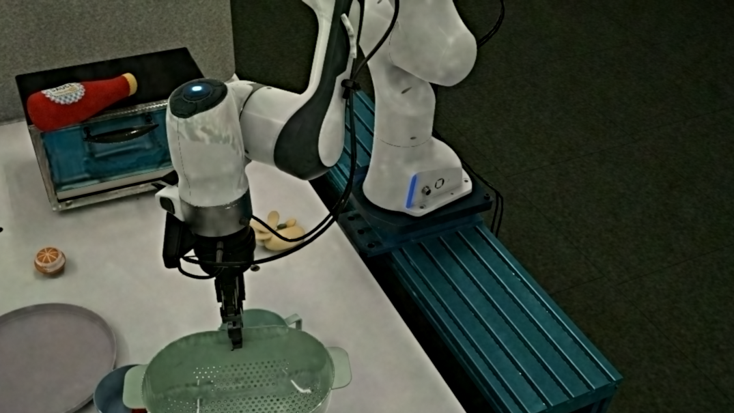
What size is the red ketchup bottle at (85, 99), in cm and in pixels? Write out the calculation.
Real size: about 22.3 cm
Edges: (29, 115), (137, 85)
Size in the image = sqrt((137 - 29)^2 + (115 - 85)^2) = 112 px
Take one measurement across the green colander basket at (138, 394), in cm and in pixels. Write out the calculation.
Real size: about 30.9 cm
Edges: (122, 401), (351, 379)
Size in the image = sqrt((351 - 122)^2 + (401 - 379)^2) = 230 px
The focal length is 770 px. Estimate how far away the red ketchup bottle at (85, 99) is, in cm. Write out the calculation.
Distance from the camera = focal length * real size / size in the image = 770 * 22.3 / 112 = 153.3 cm
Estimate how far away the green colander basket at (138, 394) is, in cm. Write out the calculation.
Distance from the camera = focal length * real size / size in the image = 770 * 30.9 / 230 = 103.4 cm
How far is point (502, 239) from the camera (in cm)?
251.0
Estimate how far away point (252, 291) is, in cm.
147.1
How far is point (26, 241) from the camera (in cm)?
154.8
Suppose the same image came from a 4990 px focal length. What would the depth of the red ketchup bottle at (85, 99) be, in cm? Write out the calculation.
Distance from the camera = focal length * real size / size in the image = 4990 * 22.3 / 112 = 993.5 cm
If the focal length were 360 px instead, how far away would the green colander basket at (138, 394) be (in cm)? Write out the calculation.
Distance from the camera = focal length * real size / size in the image = 360 * 30.9 / 230 = 48.4 cm
